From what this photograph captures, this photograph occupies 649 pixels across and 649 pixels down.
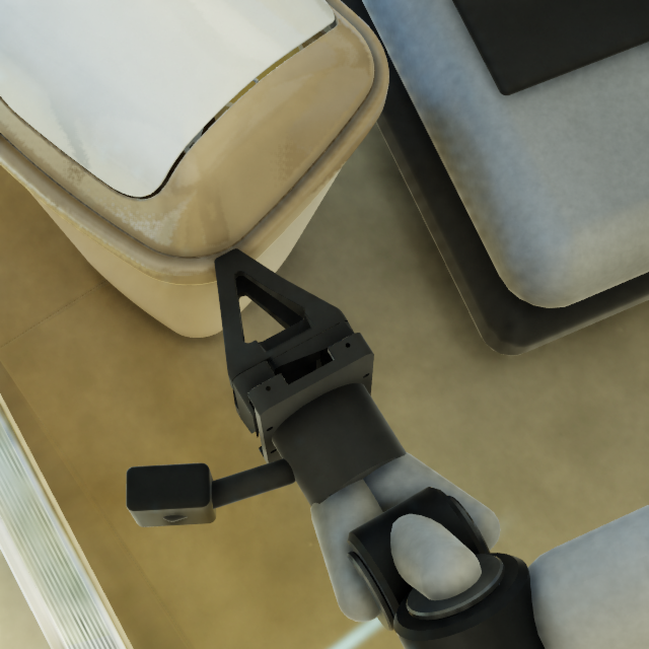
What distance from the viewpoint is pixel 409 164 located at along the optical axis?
35.87 inches

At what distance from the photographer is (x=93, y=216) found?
2.204 ft

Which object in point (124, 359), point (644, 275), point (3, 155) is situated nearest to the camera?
point (3, 155)

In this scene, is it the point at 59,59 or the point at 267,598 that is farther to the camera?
the point at 267,598

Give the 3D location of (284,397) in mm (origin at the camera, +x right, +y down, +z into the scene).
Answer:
(-19, 35, 595)

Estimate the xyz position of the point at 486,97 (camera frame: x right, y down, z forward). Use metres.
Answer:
(0.108, -0.151, 0.814)

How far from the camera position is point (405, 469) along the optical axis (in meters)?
0.611

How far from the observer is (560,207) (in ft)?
2.608

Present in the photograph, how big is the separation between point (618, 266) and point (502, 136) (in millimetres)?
115

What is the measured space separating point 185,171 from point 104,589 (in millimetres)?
409

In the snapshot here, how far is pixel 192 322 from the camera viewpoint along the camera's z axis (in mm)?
858

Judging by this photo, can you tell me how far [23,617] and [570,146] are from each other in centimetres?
47.4

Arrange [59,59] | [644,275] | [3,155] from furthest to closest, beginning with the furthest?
[644,275], [3,155], [59,59]

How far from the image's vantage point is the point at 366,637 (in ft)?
2.946

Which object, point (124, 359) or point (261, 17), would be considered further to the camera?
point (124, 359)

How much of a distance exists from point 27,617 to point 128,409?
0.188 metres

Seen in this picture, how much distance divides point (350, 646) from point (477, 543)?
1.190 ft

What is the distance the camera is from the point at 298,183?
0.682 m

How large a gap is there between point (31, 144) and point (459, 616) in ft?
1.118

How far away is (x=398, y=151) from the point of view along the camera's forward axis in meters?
0.923

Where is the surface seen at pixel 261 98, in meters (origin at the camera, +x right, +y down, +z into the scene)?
(-0.032, -0.112, 0.609)

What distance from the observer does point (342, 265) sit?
38.39 inches
